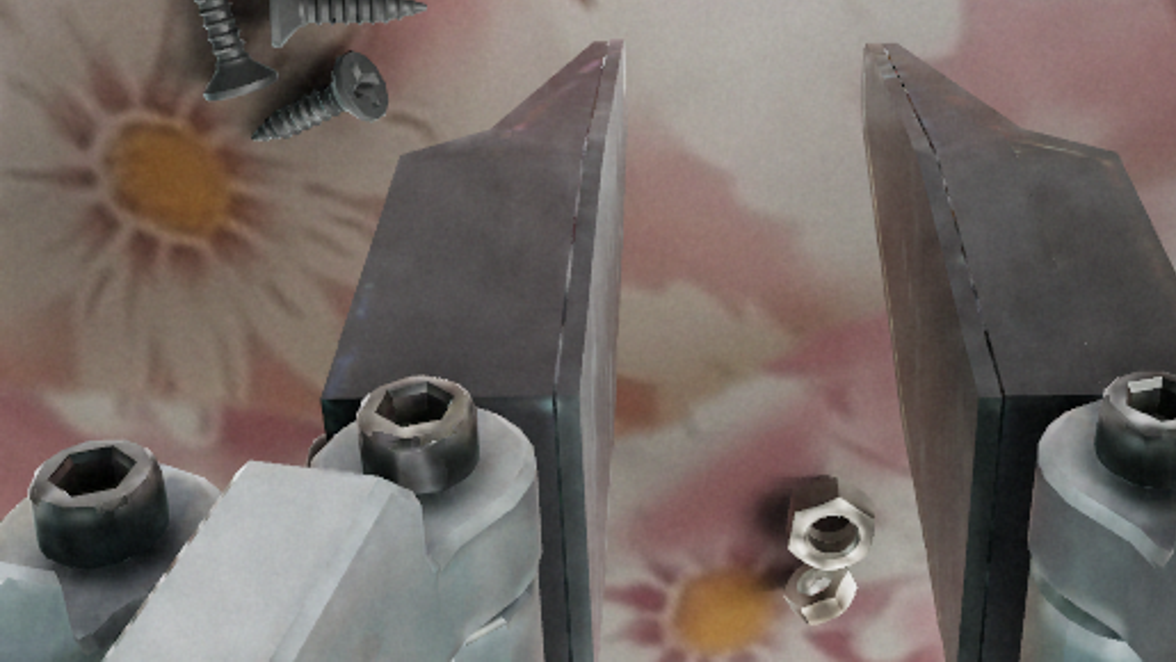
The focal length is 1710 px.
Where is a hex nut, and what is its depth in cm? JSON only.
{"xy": [832, 498], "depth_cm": 21.1}
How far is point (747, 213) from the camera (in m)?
0.197
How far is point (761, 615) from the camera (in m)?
0.226
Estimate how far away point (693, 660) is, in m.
0.230
